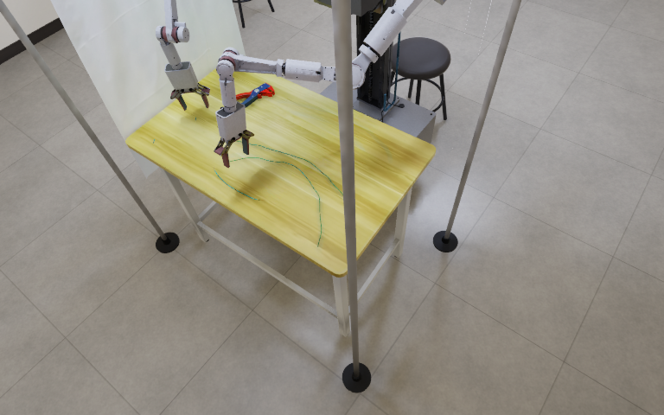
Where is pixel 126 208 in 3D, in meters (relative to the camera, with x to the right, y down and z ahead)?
(-1.111, 0.007, 2.408)

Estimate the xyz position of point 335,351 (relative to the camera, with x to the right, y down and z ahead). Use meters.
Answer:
(0.013, 0.616, 1.905)

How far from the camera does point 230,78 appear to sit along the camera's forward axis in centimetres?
121.2

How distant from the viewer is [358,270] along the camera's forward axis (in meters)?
2.119

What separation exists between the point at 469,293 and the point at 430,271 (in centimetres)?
19.6

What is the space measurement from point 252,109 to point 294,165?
0.342m

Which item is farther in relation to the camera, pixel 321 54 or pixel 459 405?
pixel 321 54

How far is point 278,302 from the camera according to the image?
2.049 meters

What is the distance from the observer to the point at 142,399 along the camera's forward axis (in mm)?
1835

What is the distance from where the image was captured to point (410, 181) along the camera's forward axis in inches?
58.09

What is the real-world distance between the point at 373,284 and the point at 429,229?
411 mm

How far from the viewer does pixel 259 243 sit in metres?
2.236

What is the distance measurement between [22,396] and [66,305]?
40.5 centimetres

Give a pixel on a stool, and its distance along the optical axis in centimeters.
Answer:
(421,60), 226.1 centimeters

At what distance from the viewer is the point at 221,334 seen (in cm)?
197.6

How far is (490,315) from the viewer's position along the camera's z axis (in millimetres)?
1958

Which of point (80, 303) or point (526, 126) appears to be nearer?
point (80, 303)

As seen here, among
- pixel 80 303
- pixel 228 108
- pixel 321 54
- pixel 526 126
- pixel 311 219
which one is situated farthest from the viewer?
pixel 321 54
